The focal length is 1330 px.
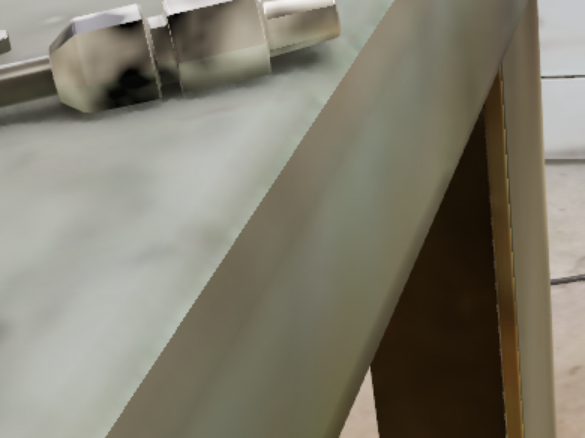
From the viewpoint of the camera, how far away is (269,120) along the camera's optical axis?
0.181 metres

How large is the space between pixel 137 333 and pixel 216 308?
13 mm

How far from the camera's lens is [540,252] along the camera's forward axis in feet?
1.252

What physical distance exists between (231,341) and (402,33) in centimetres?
8.8

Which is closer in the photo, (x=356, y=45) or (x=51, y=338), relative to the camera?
(x=51, y=338)

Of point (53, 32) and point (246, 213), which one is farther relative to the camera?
point (53, 32)

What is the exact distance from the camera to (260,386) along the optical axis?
0.158 metres

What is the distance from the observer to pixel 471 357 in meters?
0.419

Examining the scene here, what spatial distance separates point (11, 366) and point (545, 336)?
0.282 meters

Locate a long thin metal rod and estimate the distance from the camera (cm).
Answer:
(111, 56), 18.7 cm

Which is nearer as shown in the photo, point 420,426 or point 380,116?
point 380,116

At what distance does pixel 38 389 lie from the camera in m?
0.129

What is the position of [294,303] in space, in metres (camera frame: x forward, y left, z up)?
(0.170, 0.000, -0.011)

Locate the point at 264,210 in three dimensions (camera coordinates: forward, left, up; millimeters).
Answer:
(164, 3, 1)

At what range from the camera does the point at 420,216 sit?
23.4 centimetres

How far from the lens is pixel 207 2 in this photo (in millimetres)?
190

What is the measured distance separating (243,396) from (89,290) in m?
0.022

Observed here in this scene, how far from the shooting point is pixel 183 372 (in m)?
0.138
